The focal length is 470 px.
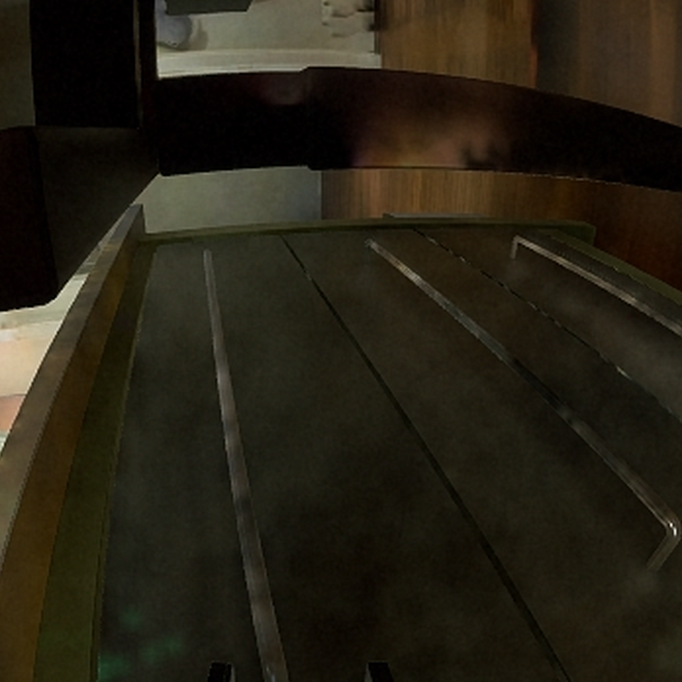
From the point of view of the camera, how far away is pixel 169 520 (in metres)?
0.220

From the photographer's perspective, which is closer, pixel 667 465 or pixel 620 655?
pixel 620 655

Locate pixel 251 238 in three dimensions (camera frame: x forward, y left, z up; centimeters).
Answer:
(68.9, 13.2, 15.5)

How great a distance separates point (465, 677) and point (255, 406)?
21.6 cm

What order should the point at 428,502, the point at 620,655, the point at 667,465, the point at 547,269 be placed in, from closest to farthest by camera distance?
the point at 620,655 < the point at 428,502 < the point at 667,465 < the point at 547,269

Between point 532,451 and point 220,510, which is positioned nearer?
point 220,510

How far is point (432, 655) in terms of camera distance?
0.537 ft

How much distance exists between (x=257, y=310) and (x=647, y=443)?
36.1 centimetres

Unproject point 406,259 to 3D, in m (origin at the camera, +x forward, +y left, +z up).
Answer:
(0.618, -0.088, 0.107)

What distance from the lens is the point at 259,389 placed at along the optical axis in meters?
0.335

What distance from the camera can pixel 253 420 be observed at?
0.990 ft

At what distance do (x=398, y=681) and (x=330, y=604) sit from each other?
47mm

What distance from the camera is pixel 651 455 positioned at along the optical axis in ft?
0.910

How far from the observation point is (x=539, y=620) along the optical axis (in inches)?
6.95

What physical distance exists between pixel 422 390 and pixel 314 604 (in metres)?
0.189

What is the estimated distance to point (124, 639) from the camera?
15.6cm

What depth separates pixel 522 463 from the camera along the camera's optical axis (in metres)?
0.273
